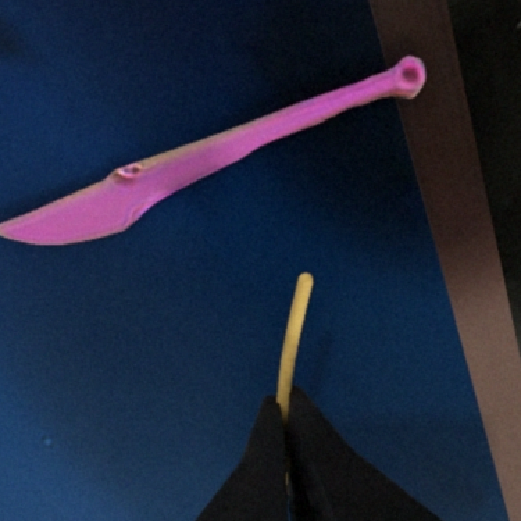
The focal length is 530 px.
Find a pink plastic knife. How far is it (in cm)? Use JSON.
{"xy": [103, 203], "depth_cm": 13.0}
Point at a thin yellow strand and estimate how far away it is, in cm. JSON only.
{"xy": [296, 320], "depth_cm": 10.7}
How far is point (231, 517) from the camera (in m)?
0.074
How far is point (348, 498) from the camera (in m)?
0.074
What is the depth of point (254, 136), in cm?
12.2
